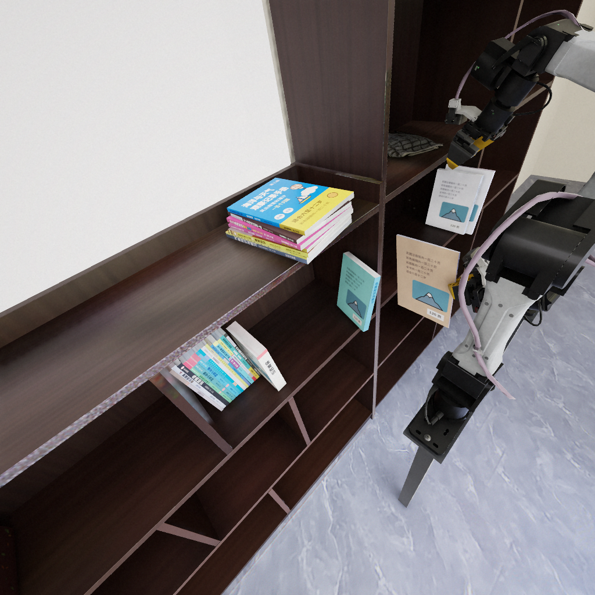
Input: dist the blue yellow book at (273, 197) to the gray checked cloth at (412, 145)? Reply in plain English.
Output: approx 51.1 cm
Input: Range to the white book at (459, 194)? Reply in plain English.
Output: About 107.7 cm from the camera.
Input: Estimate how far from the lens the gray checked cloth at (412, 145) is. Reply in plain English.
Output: Close to 84.9 cm.
